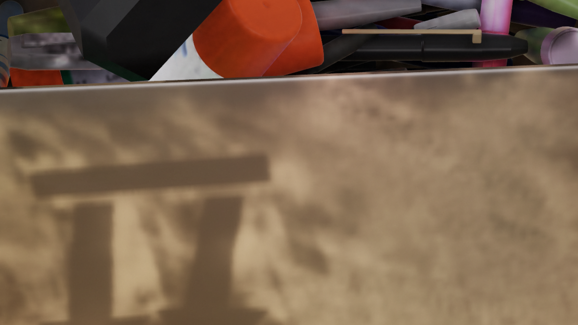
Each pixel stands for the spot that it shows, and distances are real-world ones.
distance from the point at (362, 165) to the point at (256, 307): 57 mm
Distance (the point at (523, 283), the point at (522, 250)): 12 mm
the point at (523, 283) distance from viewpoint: 597 mm
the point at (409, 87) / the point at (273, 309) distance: 83 mm
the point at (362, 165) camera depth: 569 mm
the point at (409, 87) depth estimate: 557 mm
